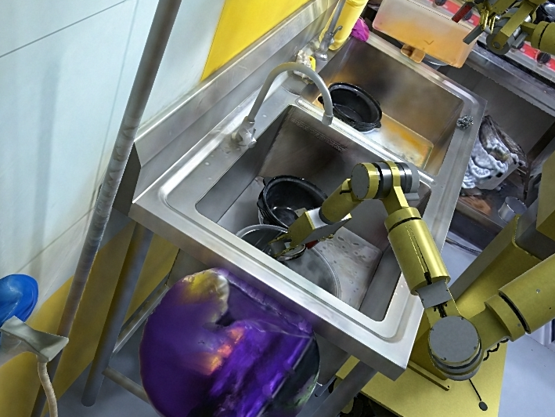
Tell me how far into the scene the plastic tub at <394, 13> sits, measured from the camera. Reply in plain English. 1.83 metres or so.
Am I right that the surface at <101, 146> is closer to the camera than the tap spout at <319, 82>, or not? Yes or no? yes
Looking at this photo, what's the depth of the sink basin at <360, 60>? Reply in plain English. Estimated at 1.96 metres.
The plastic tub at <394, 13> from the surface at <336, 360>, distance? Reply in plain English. approx 1.13 metres
